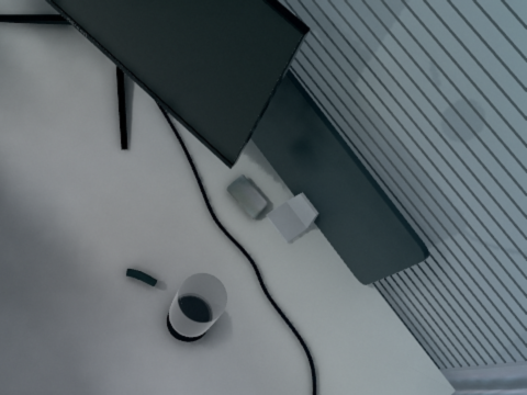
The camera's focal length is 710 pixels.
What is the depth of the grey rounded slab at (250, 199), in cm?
109.1
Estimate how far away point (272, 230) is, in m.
1.111
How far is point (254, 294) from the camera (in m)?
1.081
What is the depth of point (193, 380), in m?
1.040
